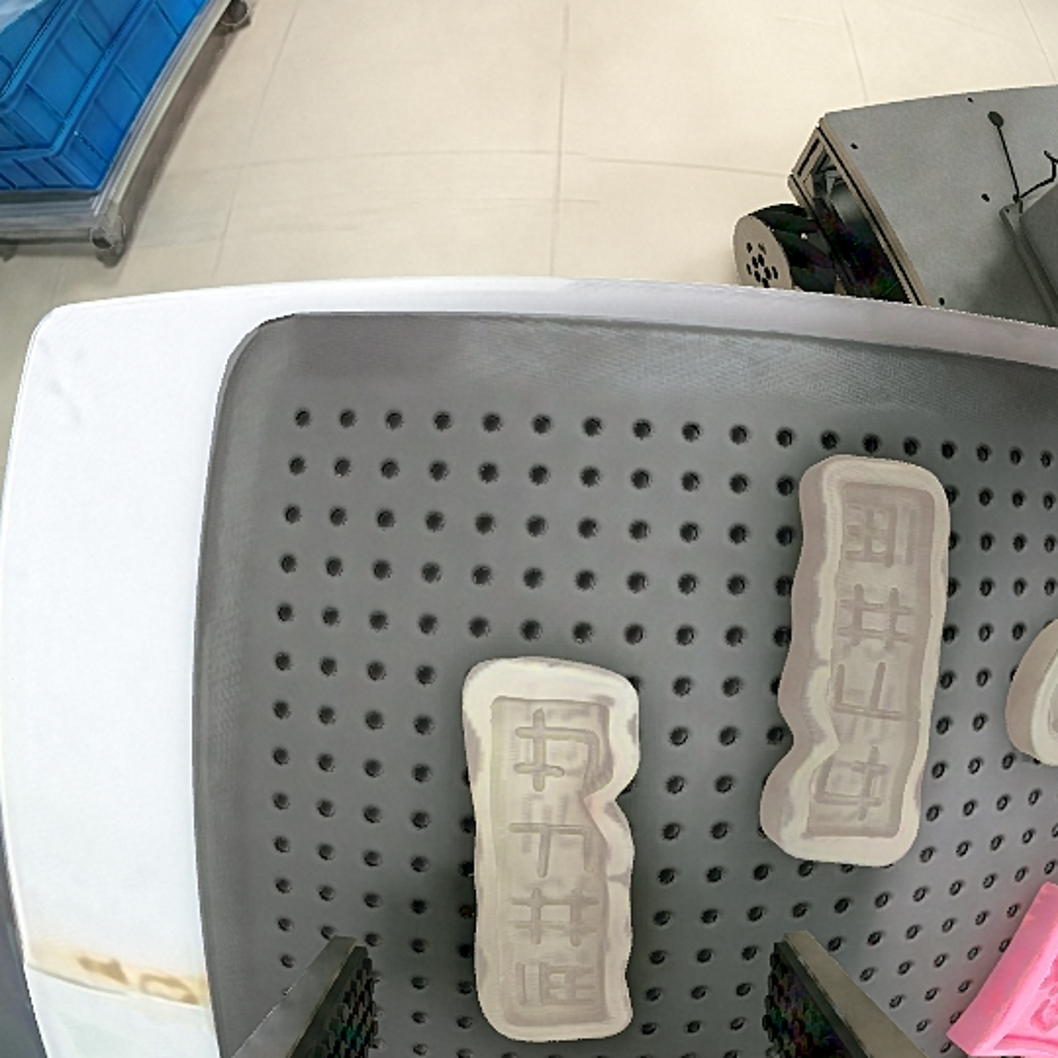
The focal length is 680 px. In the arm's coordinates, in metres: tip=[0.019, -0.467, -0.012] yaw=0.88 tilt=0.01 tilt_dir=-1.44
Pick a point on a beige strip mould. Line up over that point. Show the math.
Beige strip mould: pixel (565, 921)
Spot straight below the gripper: (567, 885)
Gap right in the image ≈ -0.001 m
Gap up in the image ≈ -0.011 m
Image right, in the arm's axes = (cos(yaw), sin(yaw)) = (cos(0.88), sin(0.88)) = (0.637, 0.771)
Image up, in the arm's axes = (-sin(yaw), cos(yaw)) = (-0.771, 0.637)
Move = gap right × image right + gap up × image up = -0.001 × (0.637, 0.771) + (-0.011) × (-0.771, 0.637) = (0.008, -0.008) m
Target = tip + move = (0.019, -0.467) + (0.008, -0.008) = (0.027, -0.475) m
Length of the move = √(0.008² + (-0.008)²) = 0.011 m
Lined up before moving (within 0.02 m)? 0.011 < 0.02, so yes
